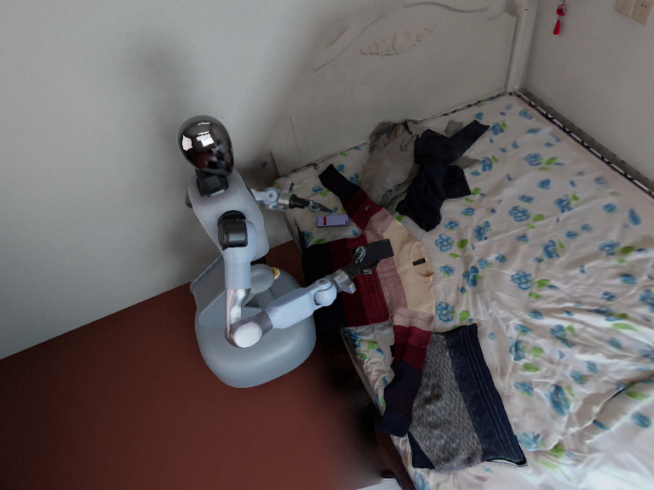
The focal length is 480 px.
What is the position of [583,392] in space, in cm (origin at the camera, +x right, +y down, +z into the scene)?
(89.2, 51.3, 166.4)

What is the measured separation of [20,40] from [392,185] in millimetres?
1631

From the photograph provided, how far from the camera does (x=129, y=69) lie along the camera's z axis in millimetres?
1949

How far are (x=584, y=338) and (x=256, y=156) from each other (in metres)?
1.685

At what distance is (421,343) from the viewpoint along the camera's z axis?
6.053 feet

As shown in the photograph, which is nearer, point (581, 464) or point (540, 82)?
point (581, 464)

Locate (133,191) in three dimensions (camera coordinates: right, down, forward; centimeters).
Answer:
(-94.1, -25.9, 232.7)

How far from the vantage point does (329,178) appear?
249.7 centimetres

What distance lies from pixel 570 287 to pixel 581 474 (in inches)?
28.98

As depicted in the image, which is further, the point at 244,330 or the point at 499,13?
the point at 499,13

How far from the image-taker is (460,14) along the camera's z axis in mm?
2355

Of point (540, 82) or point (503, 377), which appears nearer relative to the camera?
point (503, 377)

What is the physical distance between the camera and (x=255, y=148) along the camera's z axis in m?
2.422

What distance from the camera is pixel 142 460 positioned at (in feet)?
7.202

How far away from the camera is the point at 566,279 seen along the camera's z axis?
1.974 m

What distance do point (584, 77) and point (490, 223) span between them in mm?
921

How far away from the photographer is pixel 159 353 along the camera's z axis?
2.566 m

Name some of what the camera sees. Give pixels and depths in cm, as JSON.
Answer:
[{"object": "dark navy sweater", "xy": [438, 169], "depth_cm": 236.7}, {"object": "beige grey sweater", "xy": [401, 139], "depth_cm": 257.7}, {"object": "phone", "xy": [322, 221], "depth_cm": 234.8}]
